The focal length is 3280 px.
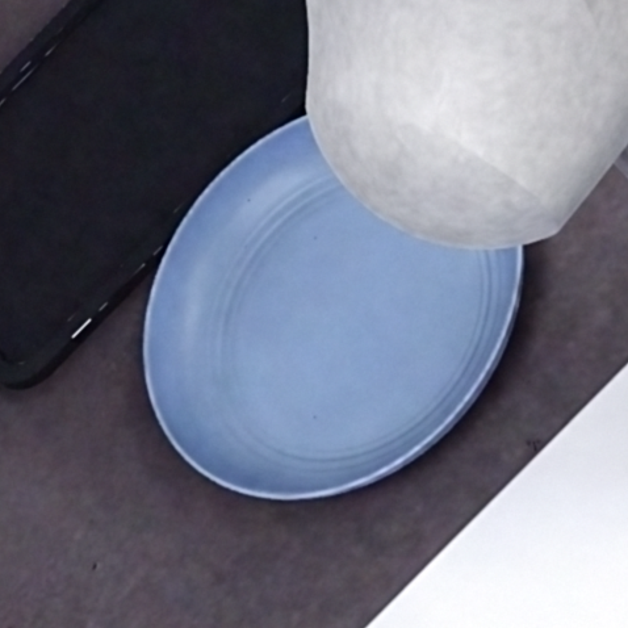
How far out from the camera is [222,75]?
161.6cm

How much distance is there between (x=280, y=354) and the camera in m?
1.524

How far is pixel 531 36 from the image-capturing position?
1.028 m

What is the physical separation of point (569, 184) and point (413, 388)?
42.9 centimetres

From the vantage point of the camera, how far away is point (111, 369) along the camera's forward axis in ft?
5.182

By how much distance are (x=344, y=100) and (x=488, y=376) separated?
0.402 meters

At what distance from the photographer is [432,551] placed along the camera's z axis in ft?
4.737

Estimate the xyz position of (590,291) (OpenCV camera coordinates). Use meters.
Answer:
(0.122, -0.010, 1.457)

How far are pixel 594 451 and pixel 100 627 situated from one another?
258mm

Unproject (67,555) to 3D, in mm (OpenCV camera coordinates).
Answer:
(-116, 114, 1547)

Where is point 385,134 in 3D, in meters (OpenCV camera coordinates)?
(0.023, -0.057, 1.043)

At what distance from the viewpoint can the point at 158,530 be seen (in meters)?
1.526

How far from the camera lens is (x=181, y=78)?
5.343ft

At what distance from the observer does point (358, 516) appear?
147.1cm

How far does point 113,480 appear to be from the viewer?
1551mm
